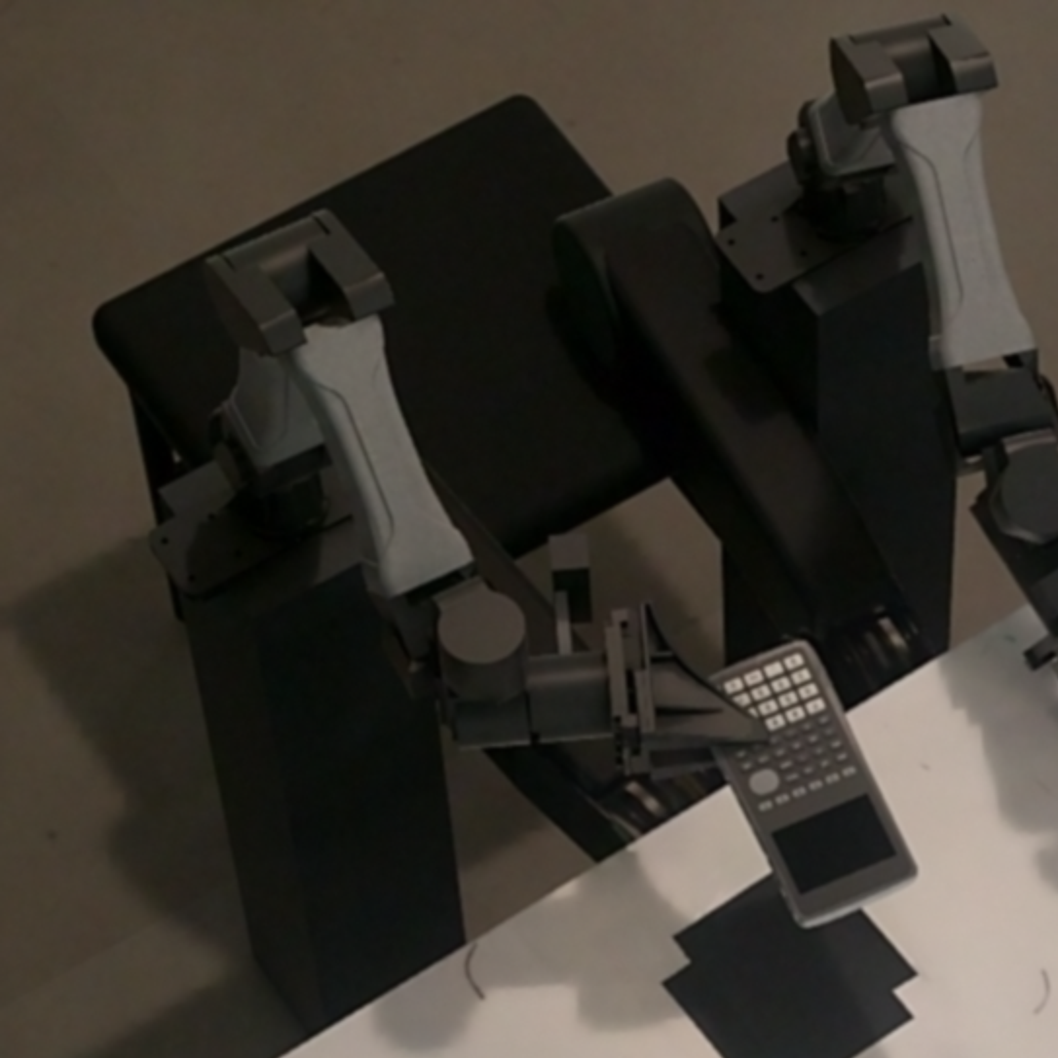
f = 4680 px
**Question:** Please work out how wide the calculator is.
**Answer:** I'd estimate 0.1 m.

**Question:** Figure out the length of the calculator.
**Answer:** I'd put the calculator at 0.2 m.

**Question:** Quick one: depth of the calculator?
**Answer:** I'd estimate 3.1 m.

